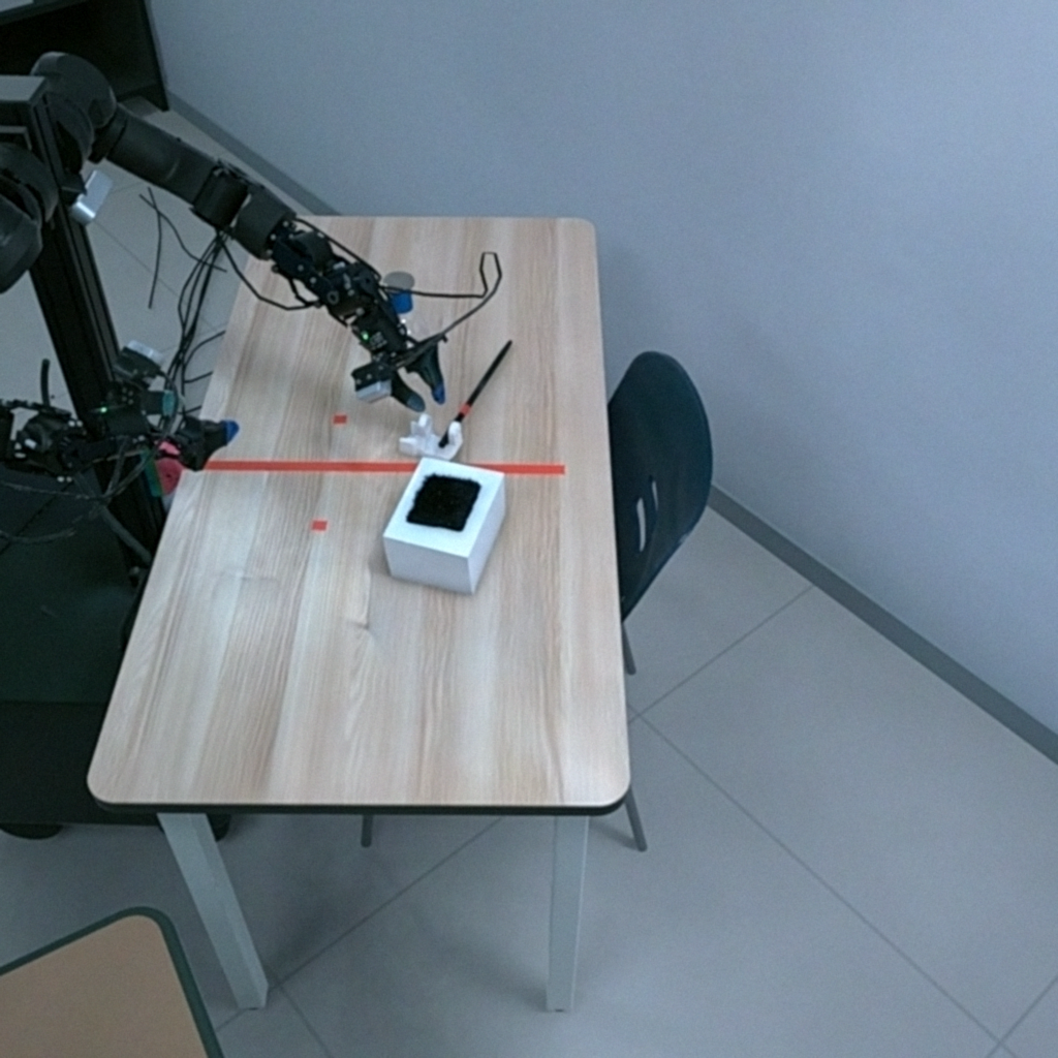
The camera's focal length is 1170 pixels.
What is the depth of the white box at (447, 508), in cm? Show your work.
Real size: about 16.7 cm
Edge pixels: (429, 584), (458, 464)
Size in the image = sqrt((458 - 429)^2 + (584 - 464)^2) = 123 px
Distance from the camera = focal length * real size / size in the image = 1170 * 16.7 / 123 = 158.9 cm
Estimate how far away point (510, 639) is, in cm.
143.9
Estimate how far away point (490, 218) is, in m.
2.109
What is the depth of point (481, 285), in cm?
196.3
